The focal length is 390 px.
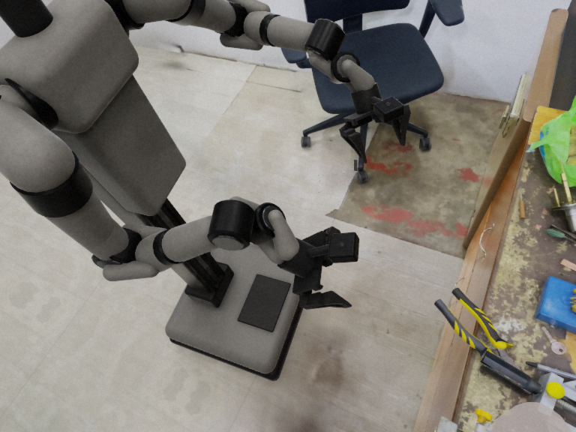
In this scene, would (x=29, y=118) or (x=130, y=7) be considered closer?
(x=29, y=118)

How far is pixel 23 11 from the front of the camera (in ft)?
1.756

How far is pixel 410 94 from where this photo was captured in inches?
59.44

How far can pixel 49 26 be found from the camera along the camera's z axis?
0.565 metres

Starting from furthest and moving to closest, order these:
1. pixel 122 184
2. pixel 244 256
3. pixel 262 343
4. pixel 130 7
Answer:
pixel 244 256 → pixel 262 343 → pixel 122 184 → pixel 130 7

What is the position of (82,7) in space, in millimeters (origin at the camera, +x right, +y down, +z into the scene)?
(-310, -314, 583)

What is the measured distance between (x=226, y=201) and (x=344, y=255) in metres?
0.191

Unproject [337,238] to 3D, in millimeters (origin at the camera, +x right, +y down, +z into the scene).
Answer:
(76, 34, 591)

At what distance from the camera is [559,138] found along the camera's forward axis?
0.802 m

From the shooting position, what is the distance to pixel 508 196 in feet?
3.170

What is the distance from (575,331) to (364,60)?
130.1 cm

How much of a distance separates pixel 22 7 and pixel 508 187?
3.563 ft

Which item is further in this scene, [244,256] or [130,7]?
[244,256]

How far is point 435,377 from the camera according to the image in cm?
115.9

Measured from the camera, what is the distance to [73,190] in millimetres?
535

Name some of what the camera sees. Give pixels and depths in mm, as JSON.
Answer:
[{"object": "chrome door handle", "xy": [572, 224], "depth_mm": 762}]

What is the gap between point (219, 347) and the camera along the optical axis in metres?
1.433

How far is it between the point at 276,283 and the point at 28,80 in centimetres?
112.9
